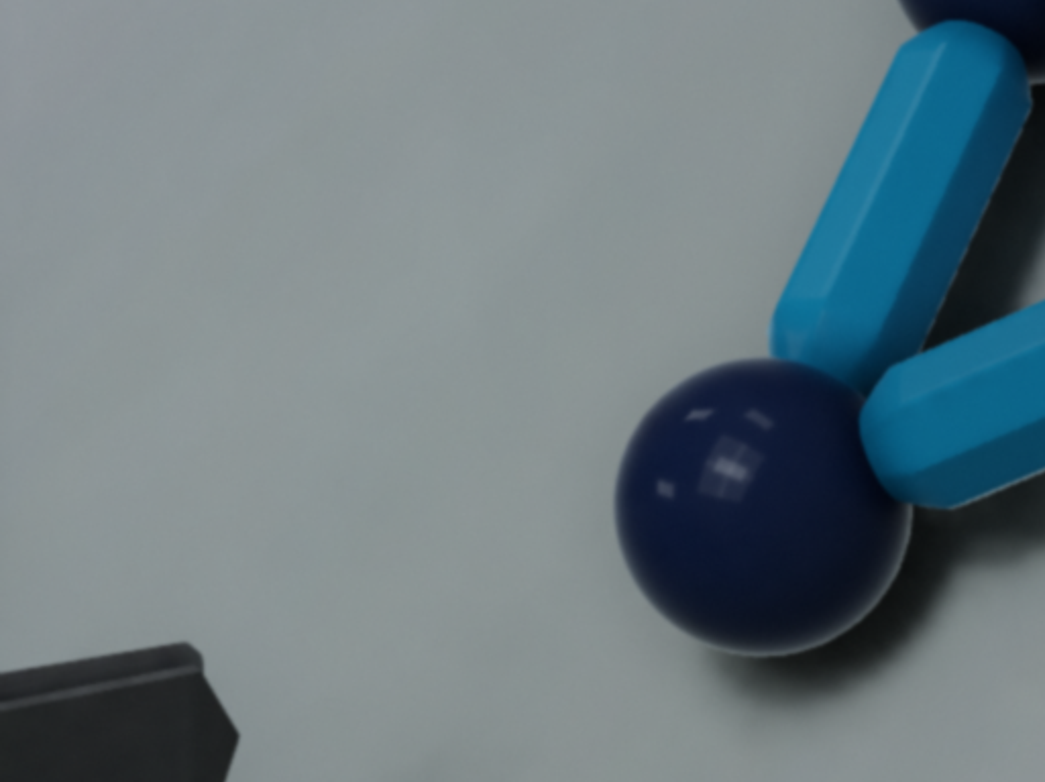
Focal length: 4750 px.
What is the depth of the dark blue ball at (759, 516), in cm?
52.6
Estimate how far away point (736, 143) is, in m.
0.61
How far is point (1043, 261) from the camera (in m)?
0.56
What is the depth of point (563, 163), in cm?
62.7
